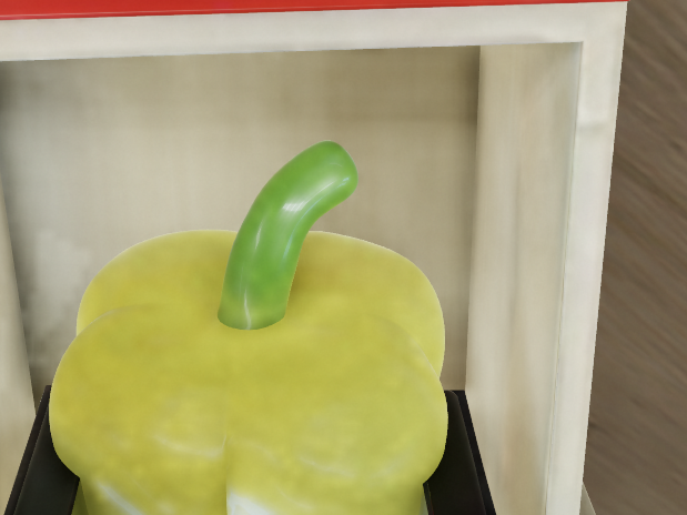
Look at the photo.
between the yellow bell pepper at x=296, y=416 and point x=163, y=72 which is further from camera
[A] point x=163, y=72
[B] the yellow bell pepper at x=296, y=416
A
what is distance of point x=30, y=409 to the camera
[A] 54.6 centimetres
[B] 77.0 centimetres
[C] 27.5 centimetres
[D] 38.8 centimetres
C
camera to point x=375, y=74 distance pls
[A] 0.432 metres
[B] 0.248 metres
B
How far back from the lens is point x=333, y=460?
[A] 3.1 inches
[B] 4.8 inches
B
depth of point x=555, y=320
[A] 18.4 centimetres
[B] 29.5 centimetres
A
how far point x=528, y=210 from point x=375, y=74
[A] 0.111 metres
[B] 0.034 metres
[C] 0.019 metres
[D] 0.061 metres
D
